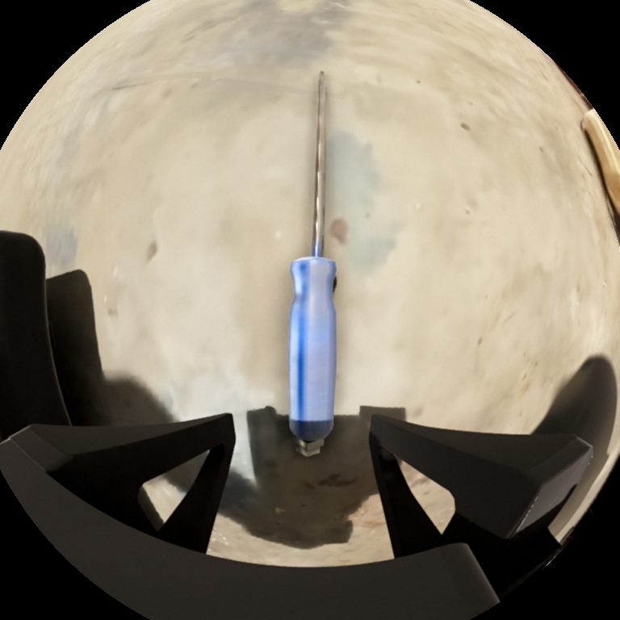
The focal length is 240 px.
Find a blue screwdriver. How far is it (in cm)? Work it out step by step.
Pixel: (318, 418)
Edge pixels: (290, 263), (335, 263)
Size in the image = 335 - 290 = 45 px
True size ≈ 2.3 cm
Distance = focal length · true size / size in the image = 240 · 2.3 / 45 = 12.3 cm
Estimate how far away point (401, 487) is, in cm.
6.0
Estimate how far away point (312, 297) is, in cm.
11.5
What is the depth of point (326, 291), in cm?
11.7
